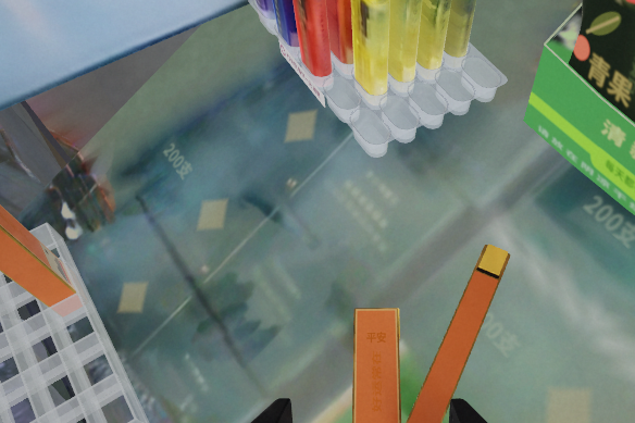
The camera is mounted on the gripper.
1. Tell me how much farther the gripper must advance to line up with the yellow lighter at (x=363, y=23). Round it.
16 cm
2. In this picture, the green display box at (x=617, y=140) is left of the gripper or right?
right
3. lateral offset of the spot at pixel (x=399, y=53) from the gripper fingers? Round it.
right by 1 cm
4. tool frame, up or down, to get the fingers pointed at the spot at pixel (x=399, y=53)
up
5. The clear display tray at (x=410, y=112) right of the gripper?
yes
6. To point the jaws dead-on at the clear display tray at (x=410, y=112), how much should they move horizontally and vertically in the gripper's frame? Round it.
right by 2 cm and up by 4 cm
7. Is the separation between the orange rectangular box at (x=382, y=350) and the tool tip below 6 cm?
no
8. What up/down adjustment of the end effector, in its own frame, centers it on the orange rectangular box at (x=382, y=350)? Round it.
down by 3 cm
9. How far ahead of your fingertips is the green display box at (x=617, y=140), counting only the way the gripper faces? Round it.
13 cm
